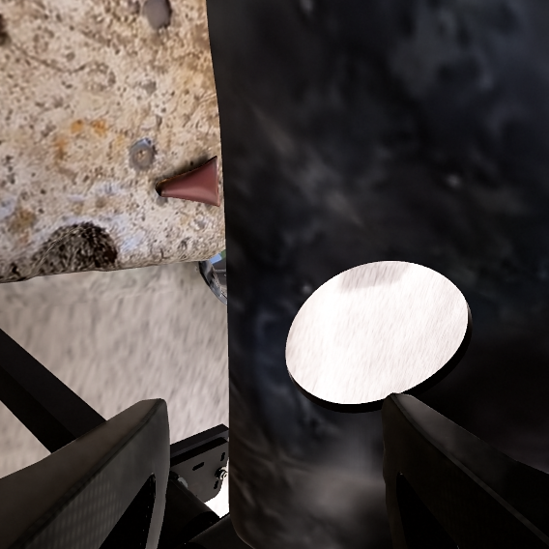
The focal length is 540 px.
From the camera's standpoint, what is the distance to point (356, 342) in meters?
1.678

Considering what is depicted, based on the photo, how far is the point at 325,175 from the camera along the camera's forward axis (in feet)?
0.347

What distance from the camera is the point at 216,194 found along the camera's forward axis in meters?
0.435

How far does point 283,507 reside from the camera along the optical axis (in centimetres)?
13.7

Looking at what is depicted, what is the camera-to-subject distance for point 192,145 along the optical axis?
1.353 ft

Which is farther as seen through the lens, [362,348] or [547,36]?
[362,348]

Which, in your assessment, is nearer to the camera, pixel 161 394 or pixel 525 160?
pixel 525 160

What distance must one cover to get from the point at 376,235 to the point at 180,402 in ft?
3.526

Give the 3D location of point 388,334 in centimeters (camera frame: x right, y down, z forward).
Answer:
(38.6, 20.5, 185.0)

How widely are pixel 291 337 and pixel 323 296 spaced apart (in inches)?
5.66

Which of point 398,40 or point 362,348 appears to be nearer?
point 398,40

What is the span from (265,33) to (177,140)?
0.310 meters

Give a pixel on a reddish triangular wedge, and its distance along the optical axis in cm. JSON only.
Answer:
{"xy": [201, 186], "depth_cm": 42.4}

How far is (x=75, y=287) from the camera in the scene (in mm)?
837

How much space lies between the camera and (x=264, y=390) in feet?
0.414

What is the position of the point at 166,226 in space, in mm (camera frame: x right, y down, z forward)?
(-84, -37, 420)

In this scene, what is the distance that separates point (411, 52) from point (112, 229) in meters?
0.317

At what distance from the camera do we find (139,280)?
931mm
